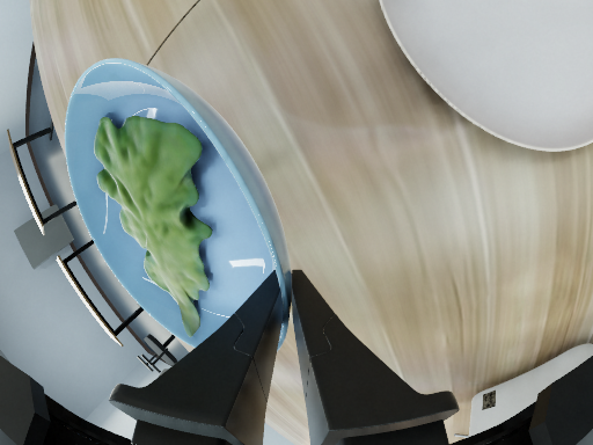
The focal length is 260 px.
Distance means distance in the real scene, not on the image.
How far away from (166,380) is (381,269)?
0.803ft

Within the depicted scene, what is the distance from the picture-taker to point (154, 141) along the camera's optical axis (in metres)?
0.115

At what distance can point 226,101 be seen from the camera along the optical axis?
9.46 inches

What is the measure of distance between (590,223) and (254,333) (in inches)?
11.32

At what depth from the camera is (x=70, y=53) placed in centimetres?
32.6

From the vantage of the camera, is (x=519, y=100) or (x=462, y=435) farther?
(x=462, y=435)

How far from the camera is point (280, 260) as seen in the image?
0.273 feet

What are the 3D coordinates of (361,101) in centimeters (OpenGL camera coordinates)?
(5.2, 9.6, -18.8)

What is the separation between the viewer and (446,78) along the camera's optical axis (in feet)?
0.467

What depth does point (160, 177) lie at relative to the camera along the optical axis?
0.396ft

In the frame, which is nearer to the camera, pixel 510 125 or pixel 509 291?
pixel 510 125

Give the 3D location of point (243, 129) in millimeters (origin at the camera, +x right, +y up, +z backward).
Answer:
(-53, 94, -248)

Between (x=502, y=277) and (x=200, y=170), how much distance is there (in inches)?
10.76

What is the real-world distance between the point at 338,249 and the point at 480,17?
25.0cm

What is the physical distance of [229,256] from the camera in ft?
0.468

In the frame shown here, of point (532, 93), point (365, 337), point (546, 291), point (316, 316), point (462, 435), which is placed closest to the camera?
point (316, 316)

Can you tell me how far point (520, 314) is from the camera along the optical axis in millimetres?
201
